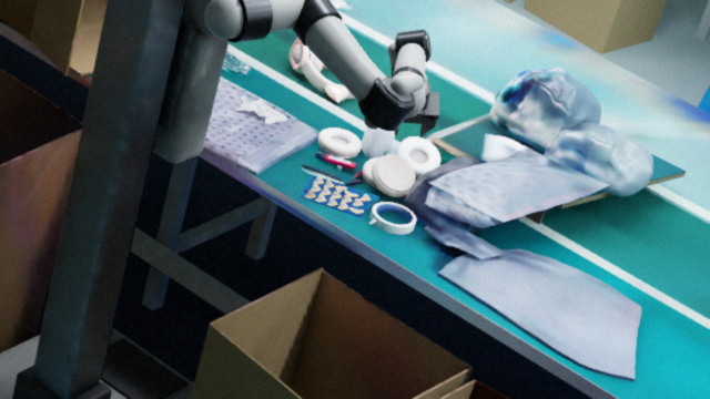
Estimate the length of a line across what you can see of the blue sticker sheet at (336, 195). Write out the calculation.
Actual size ≈ 13.9 cm
Endpoints: (306, 185), (370, 207)
Size in pixels = sqrt((370 - 306)^2 + (207 - 185)^2) = 68 px
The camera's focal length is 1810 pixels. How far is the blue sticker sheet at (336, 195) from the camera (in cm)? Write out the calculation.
Depth = focal length * actual size / size in pixels = 1810 * 13.9 / 68 = 370.0 cm
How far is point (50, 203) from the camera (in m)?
3.881
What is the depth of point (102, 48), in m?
3.302
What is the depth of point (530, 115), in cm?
390.5
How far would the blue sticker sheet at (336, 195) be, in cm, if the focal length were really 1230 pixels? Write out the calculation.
Depth = focal length * actual size / size in pixels = 1230 * 13.9 / 68 = 251.4 cm
